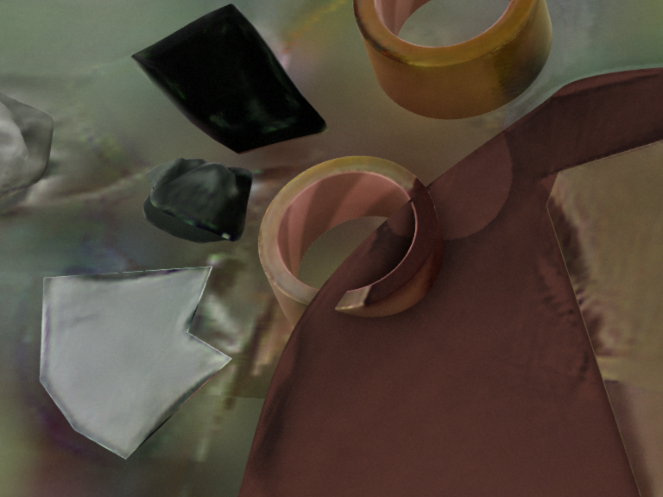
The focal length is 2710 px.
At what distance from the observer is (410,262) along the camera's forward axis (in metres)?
1.455

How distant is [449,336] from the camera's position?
4.810 ft

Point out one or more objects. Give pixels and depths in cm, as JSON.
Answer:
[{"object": "white scrap", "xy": [116, 329], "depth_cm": 152.7}, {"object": "pale tape roll", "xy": [368, 194], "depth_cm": 151.2}]

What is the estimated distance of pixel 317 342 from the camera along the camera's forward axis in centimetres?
144.3

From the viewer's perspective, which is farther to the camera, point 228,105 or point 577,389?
point 228,105

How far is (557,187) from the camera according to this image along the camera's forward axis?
1.510 meters

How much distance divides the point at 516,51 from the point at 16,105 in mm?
306

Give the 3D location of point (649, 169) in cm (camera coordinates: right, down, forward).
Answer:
(17.6, -4.4, 150.2)

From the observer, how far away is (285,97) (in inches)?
61.04

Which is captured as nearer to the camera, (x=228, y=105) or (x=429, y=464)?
(x=429, y=464)

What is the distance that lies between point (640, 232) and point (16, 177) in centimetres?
36.8

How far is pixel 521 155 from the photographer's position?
1.517 meters

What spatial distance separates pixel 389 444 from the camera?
1.440 metres

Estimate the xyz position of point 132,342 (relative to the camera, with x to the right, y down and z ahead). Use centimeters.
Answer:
(-11.2, 5.3, 152.0)

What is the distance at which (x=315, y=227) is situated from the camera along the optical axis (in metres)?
1.524

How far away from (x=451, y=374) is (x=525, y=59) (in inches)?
7.77

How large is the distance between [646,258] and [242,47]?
272 millimetres

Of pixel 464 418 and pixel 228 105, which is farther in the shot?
pixel 228 105
